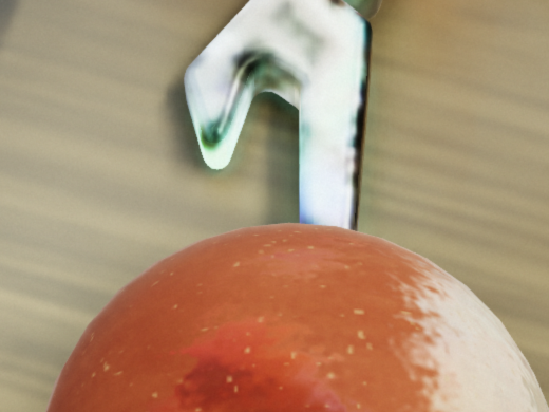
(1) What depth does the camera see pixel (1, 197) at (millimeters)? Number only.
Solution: 416
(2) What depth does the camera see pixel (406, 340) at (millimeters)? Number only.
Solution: 315
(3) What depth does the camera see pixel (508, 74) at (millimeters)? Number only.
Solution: 423
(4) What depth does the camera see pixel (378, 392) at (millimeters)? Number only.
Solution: 309
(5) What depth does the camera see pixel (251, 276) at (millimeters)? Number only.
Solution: 322
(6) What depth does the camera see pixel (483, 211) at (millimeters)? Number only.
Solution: 411
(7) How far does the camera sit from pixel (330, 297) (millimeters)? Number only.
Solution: 317
